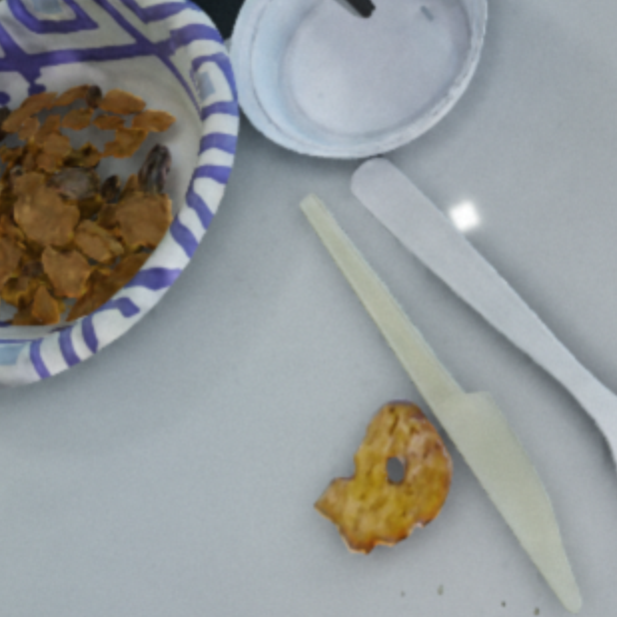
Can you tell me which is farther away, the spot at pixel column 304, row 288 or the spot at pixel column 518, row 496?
The spot at pixel column 304, row 288
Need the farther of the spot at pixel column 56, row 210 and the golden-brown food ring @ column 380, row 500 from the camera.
The spot at pixel column 56, row 210
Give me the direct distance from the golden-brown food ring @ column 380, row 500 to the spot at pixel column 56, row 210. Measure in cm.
15.4 cm
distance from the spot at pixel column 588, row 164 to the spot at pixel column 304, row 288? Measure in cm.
10.0 cm
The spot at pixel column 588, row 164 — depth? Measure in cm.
29.1 cm
